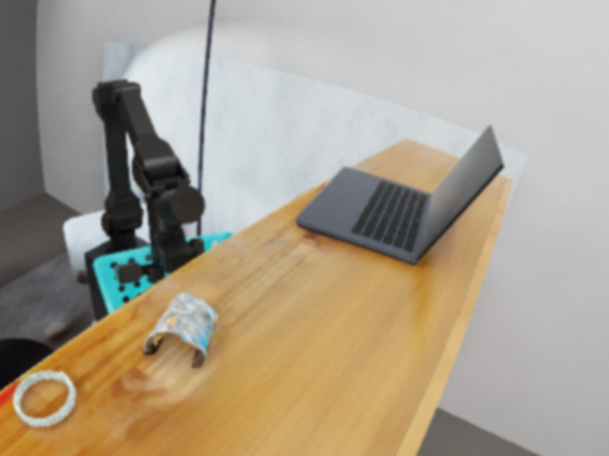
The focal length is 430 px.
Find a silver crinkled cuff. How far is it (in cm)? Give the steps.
Pixel: (188, 318)
Edges: (158, 321), (212, 336)
Size in the image = sqrt((212 - 158)^2 + (336 - 321)^2) = 56 px
Actual size: about 5.9 cm
Depth = focal length * actual size / size in the image = 430 * 5.9 / 56 = 45.3 cm
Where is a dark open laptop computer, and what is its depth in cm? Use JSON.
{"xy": [348, 201], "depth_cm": 80.5}
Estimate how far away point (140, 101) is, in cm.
66.2
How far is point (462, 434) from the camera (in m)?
1.853
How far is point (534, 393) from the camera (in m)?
1.672
